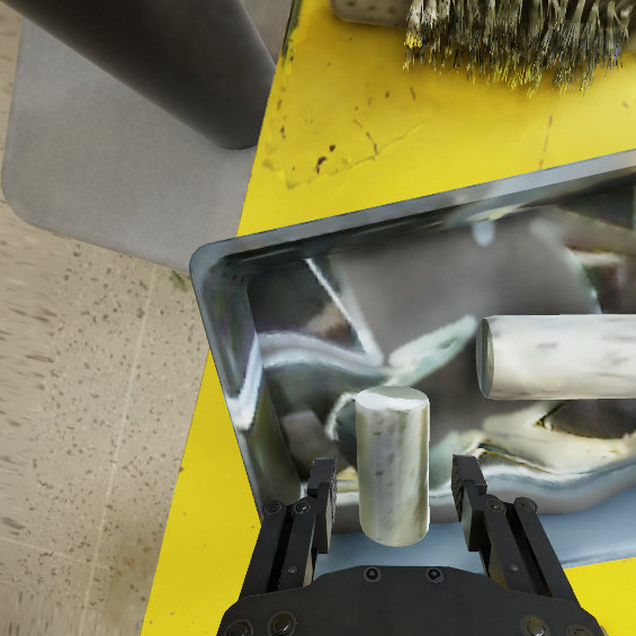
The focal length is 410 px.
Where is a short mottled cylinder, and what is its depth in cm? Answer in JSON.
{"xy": [379, 441], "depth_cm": 15.3}
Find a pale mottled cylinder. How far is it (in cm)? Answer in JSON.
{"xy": [623, 343], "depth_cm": 14.5}
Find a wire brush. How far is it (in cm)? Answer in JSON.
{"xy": [570, 28], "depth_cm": 18.2}
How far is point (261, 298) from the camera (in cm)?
18.1
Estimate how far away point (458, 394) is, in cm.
19.1
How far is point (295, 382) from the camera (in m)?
0.186
